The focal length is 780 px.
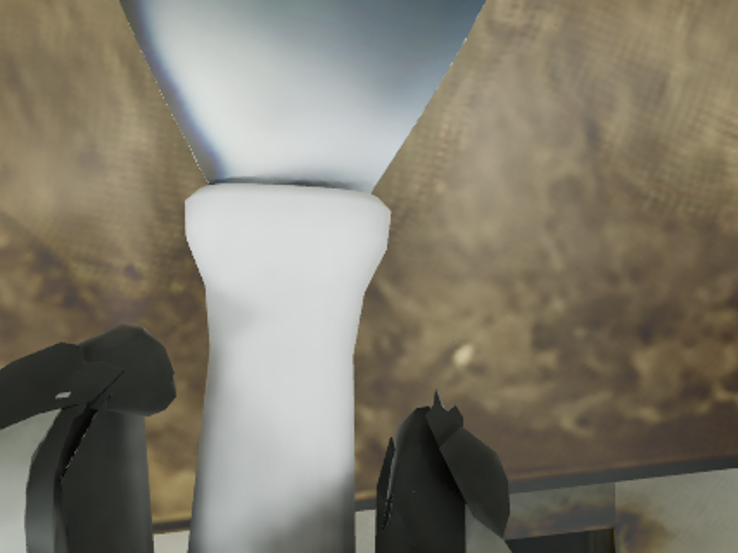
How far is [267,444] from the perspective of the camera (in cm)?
11.3

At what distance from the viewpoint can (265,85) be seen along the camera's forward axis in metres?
0.131

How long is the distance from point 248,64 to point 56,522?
8.2 centimetres

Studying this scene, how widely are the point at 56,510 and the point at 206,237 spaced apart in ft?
0.164

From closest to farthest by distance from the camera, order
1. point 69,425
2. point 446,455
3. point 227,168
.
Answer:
point 69,425
point 446,455
point 227,168

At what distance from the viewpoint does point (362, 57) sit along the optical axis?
13.4 cm

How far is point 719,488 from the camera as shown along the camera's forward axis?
26.0 centimetres

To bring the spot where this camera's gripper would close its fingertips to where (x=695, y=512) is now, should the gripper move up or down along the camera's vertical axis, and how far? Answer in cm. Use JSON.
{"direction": "down", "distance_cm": 5.2}

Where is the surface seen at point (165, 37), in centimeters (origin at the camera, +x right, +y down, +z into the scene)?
(-3.5, -4.1, 13.1)

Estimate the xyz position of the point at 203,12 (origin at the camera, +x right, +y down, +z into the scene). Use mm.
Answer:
(-28, -45, 132)

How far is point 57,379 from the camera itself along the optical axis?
0.088 metres

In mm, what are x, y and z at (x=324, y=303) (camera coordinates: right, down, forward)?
(-7, 4, 118)

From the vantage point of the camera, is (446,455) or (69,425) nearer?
(69,425)

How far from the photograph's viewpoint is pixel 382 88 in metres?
0.133

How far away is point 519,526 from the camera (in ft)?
0.848

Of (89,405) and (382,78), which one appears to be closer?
(89,405)

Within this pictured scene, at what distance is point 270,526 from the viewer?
111mm

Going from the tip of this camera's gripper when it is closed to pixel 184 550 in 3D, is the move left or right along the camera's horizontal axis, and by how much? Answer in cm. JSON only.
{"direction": "left", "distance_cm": 4.6}

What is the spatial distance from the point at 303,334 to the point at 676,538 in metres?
0.202

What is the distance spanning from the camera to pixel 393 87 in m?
0.133

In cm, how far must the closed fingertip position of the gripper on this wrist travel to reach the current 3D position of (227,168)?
4.5

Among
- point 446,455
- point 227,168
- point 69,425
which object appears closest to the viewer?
point 69,425

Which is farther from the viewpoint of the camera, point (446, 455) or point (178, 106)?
point (178, 106)

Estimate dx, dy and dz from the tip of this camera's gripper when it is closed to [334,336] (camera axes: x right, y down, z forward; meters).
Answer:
(0.010, -0.017, -0.008)

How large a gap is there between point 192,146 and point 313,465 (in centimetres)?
5.6
